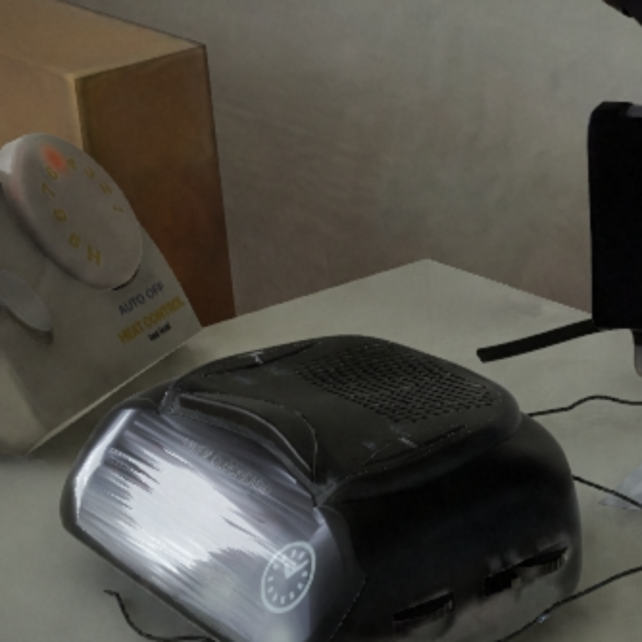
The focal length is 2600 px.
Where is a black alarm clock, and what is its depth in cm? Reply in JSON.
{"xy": [316, 494], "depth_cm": 64.6}
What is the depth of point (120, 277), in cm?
83.6
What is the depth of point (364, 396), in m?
0.69
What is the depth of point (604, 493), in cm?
75.5
